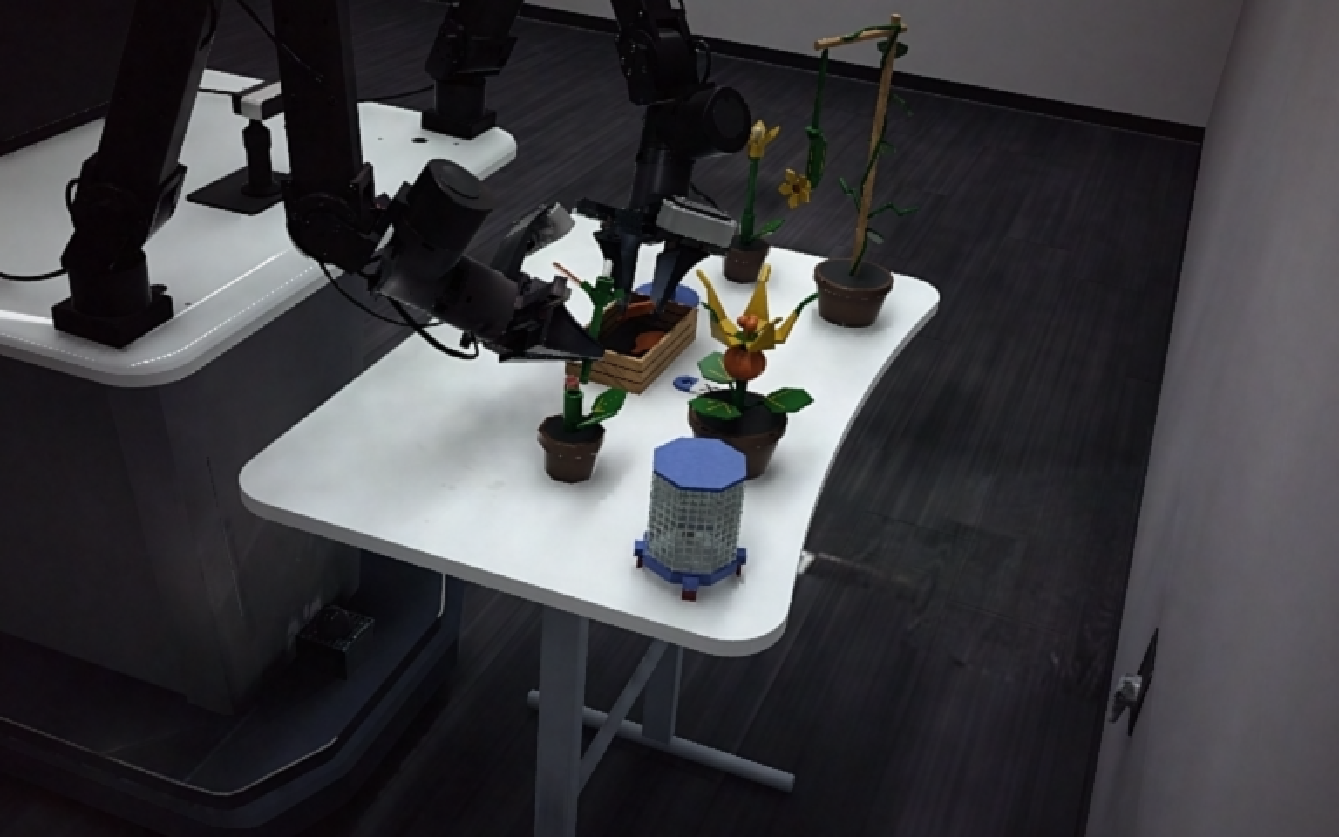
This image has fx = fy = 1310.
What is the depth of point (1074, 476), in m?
2.453
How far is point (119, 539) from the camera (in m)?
1.485
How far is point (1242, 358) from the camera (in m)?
1.354
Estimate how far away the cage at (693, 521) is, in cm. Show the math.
Actual size ≈ 12.1 cm
Endpoints: (684, 599), (704, 438)
Apparent size = √((704 - 684)² + (599 - 438)²) = 162 px
Distance = focal length × actual size / apparent size = 1310 × 12.1 / 162 = 97.8 cm
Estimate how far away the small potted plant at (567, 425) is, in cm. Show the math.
Actual size ≈ 5.6 cm
Endpoints: (546, 416), (604, 441)
Apparent size = √((604 - 546)² + (441 - 416)²) = 63 px
Distance = focal length × actual size / apparent size = 1310 × 5.6 / 63 = 116.4 cm
